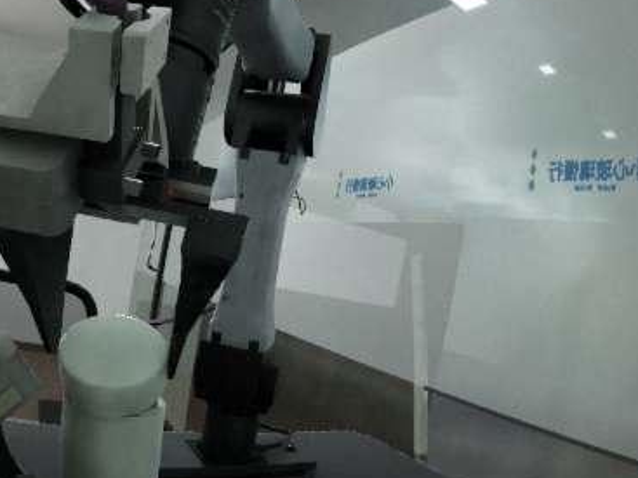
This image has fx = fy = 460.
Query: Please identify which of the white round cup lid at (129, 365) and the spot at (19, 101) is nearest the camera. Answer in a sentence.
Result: The spot at (19, 101) is nearer the lens.
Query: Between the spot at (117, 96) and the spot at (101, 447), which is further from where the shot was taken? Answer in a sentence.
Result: The more distant is the spot at (101, 447).
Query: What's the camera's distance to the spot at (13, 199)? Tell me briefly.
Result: Somewhere near 3.8 inches.
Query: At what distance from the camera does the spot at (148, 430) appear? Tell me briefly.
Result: Roughly 8.5 inches.
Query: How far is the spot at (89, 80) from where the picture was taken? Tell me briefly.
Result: Estimated at 3.4 inches.
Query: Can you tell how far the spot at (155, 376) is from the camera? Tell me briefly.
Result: Approximately 8.3 inches.
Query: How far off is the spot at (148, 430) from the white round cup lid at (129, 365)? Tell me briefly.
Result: 1.5 inches or so.
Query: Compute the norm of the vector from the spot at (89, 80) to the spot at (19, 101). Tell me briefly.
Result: approx 1.1 inches
